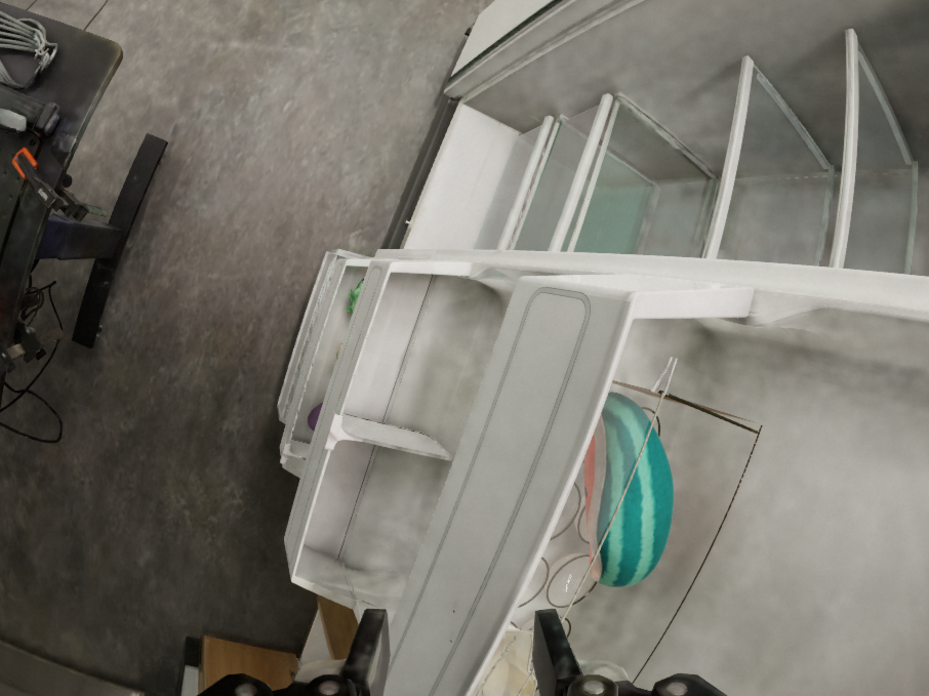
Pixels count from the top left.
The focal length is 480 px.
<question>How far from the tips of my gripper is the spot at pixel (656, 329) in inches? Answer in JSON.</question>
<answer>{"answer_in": 9.1}</answer>
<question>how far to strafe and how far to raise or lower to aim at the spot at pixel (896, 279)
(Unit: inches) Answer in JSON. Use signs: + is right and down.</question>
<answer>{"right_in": 10.1, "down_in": -4.8}</answer>
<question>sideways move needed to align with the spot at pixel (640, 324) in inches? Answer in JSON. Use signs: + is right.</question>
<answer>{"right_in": 4.5}</answer>
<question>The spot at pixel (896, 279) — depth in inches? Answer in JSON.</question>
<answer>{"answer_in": 7.8}</answer>
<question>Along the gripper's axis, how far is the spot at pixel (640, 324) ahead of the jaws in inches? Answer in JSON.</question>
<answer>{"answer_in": 6.1}</answer>
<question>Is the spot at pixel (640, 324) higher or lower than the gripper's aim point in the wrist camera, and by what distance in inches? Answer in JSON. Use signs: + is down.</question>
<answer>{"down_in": -4.0}</answer>
